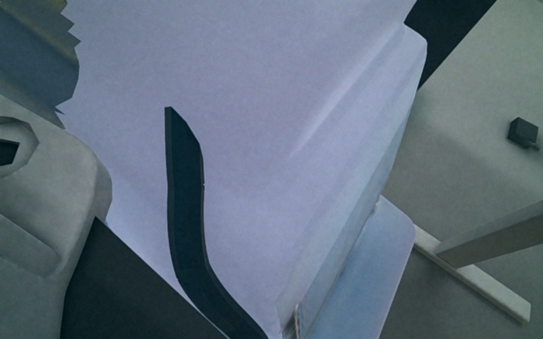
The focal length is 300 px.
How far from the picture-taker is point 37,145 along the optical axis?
0.220 ft

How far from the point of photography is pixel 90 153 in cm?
6.7

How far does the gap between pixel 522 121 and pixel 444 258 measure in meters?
0.96

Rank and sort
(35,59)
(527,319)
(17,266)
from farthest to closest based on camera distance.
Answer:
(527,319)
(35,59)
(17,266)

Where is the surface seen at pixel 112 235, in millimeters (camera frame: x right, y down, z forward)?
(-33, 14, 62)

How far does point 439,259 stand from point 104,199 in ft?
3.64

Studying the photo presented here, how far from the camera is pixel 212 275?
13.3cm

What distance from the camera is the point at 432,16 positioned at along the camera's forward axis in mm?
301

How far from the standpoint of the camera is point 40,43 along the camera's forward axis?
14.3 cm

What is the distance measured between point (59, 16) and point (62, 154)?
89mm

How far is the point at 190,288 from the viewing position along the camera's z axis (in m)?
0.13

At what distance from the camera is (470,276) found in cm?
95.8

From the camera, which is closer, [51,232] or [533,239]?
[51,232]

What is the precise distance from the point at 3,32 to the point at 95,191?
0.492 feet

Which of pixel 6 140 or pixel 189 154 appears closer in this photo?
pixel 6 140

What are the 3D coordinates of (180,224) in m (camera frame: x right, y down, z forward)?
(-0.037, 0.022, 0.119)

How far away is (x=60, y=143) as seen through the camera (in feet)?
0.22

